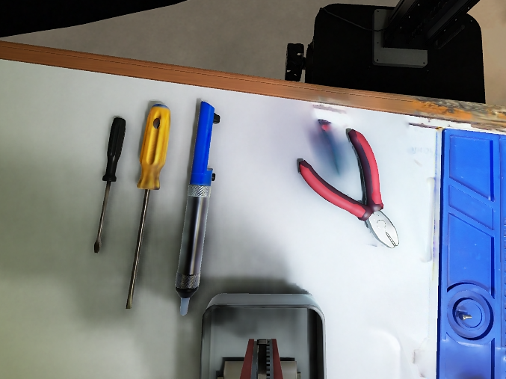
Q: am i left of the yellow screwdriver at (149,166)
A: No.
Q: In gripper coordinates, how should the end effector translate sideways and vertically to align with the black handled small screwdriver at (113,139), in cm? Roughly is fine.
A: The sideways and vertical offset from the gripper's axis to the black handled small screwdriver at (113,139) is 13 cm left and 16 cm up.
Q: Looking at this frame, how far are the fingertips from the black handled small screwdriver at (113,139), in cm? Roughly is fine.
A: Right now, the black handled small screwdriver at (113,139) is 21 cm from the gripper tips.
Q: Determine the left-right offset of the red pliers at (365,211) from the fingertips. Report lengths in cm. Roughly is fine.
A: Seen from the wrist camera, the red pliers at (365,211) is offset from the fingertips by 9 cm right.
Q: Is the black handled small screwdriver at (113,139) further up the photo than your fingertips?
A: Yes.
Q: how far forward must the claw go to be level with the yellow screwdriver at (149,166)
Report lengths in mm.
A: Along the tool axis, the yellow screwdriver at (149,166) sits beyond the tool tip by 17 mm.
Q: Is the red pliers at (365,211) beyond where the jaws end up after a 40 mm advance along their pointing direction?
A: No.
